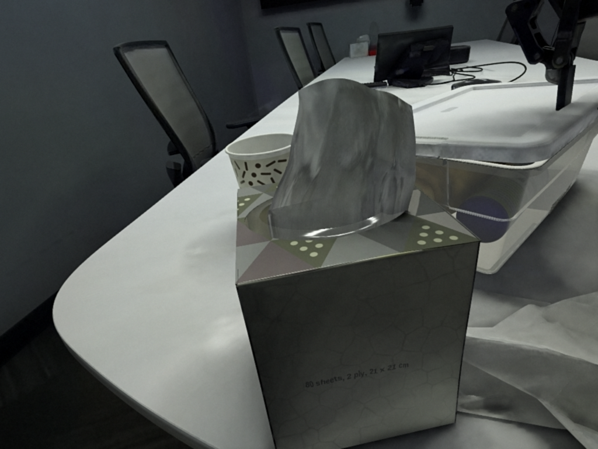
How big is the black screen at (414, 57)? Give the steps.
Physical span ≈ 26.6 cm
Endpoints: (375, 62), (449, 54)
Span in the image = √((449 − 375)² + (62 − 54)²) = 74 px
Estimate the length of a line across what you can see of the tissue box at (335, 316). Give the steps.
Physical span ≈ 11.1 cm
Endpoints: (243, 314), (468, 319)
Span in the image = √((468 − 243)² + (319 − 314)²) = 225 px
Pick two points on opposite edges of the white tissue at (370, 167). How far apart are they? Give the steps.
Physical span ≈ 6.4 cm
Endpoints: (290, 147), (415, 179)
Span in the image = √((415 − 290)² + (179 − 147)²) = 129 px
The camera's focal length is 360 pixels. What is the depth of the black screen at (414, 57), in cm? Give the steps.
Depth = focal length × physical span / span in the image = 360 × 26.6 / 74 = 129.4 cm
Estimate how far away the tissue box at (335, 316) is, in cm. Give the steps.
Depth = focal length × physical span / span in the image = 360 × 11.1 / 225 = 17.8 cm
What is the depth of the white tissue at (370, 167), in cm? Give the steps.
Depth = focal length × physical span / span in the image = 360 × 6.4 / 129 = 17.9 cm
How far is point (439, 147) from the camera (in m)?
0.294
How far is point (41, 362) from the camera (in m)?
1.325
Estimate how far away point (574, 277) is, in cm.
32.3
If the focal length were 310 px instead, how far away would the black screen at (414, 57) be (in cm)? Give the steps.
Depth = focal length × physical span / span in the image = 310 × 26.6 / 74 = 111.4 cm
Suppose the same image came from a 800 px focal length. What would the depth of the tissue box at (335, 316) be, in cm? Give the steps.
Depth = focal length × physical span / span in the image = 800 × 11.1 / 225 = 39.5 cm
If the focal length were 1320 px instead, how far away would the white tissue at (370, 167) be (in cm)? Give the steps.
Depth = focal length × physical span / span in the image = 1320 × 6.4 / 129 = 65.5 cm
